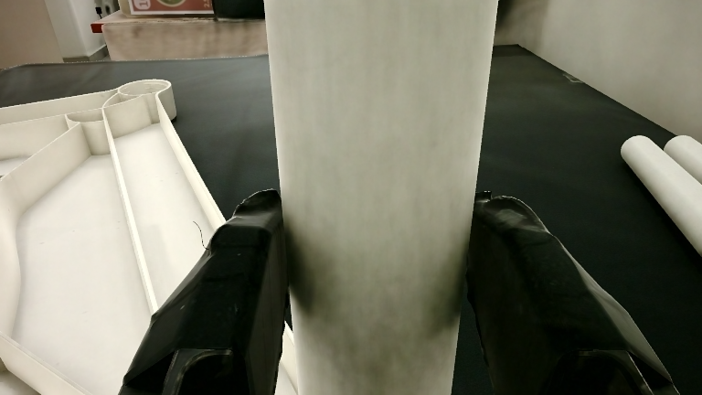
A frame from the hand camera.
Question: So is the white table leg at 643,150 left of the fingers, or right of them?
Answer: right

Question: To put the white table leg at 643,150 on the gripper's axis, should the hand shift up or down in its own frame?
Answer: down

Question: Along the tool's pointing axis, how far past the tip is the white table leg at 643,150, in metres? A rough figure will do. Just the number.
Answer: 0.28

